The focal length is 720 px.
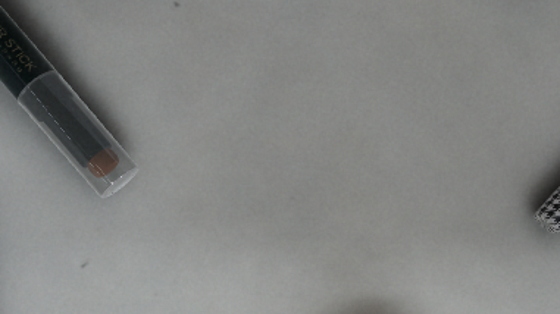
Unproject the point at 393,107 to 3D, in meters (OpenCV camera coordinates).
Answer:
(0.040, -0.017, 0.256)

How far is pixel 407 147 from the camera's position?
255 millimetres

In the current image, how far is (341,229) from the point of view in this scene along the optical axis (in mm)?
248

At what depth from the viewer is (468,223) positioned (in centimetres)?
25.2

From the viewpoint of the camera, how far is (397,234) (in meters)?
0.249

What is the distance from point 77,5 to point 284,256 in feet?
0.373

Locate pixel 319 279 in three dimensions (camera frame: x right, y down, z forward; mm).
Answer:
(13, 42, 244)

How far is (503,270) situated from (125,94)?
0.144 metres

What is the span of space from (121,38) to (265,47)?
0.051m

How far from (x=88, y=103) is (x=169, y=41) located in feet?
0.116

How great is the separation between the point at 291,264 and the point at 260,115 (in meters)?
0.053

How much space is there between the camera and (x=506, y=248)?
0.826 ft

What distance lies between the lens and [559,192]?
0.249 m

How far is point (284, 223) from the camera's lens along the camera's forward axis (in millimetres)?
246

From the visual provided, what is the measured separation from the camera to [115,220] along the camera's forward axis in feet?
0.790

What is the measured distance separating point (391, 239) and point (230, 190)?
58mm

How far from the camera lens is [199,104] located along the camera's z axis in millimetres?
250

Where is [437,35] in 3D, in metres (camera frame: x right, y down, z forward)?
(0.056, -0.044, 0.262)
